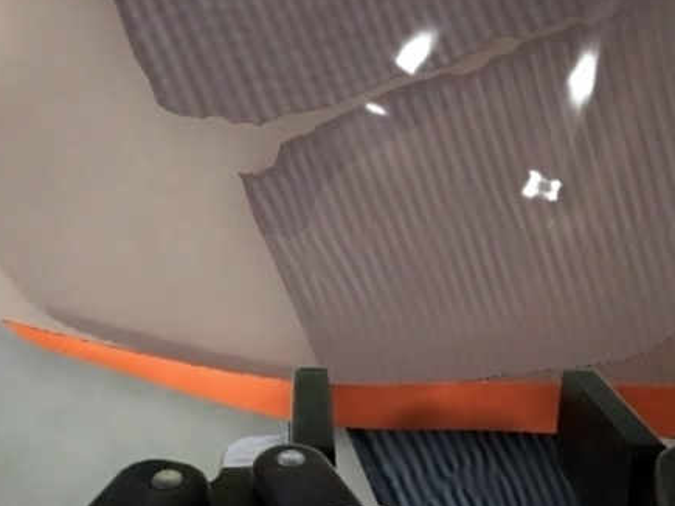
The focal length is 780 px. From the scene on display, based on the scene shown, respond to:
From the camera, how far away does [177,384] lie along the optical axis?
0.165 meters

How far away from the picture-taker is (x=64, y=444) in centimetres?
17.7

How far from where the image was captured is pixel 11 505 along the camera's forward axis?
18.1 cm

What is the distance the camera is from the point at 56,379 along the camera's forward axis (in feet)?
0.561

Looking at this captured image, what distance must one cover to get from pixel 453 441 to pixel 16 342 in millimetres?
101

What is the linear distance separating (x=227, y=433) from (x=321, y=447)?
56mm

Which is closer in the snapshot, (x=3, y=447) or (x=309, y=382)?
(x=309, y=382)

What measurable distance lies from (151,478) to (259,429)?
68mm

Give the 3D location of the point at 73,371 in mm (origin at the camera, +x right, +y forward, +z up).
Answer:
(-59, 171, -26)

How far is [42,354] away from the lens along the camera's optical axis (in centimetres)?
16.9

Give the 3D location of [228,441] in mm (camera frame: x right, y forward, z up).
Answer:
(-25, 179, -44)

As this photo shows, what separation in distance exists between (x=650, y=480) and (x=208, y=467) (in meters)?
0.099

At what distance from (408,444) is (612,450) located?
0.053m

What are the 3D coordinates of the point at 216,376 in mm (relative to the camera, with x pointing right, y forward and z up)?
(-26, 165, -26)

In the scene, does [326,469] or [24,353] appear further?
[24,353]

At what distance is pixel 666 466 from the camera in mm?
120

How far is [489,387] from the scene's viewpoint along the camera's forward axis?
0.171 meters

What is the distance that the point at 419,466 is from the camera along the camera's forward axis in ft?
0.596

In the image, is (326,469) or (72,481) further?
(72,481)

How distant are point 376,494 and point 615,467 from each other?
0.065 meters

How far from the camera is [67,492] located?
181 mm

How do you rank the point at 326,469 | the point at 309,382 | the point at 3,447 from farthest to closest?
1. the point at 3,447
2. the point at 309,382
3. the point at 326,469

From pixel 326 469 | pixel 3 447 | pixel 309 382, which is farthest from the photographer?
pixel 3 447
